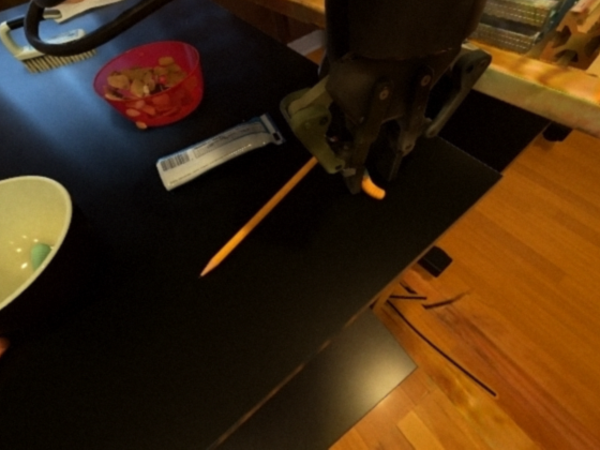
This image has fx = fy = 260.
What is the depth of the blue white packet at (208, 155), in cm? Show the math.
True size ≈ 13.0 cm
Edges: (161, 178), (275, 124)
Apparent size = √((275 - 161)² + (178 - 124)²) = 126 px
Distance from the camera = focal length · true size / apparent size = 260 · 13.0 / 126 = 26.8 cm
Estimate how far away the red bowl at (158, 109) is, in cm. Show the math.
True size ≈ 11.6 cm
Edges: (96, 94), (202, 76)
Apparent size = √((202 - 96)² + (94 - 76)²) = 108 px
Distance from the camera = focal length · true size / apparent size = 260 · 11.6 / 108 = 27.9 cm
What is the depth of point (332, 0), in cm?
11.6
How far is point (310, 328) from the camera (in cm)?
18.2
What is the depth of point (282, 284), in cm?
20.1
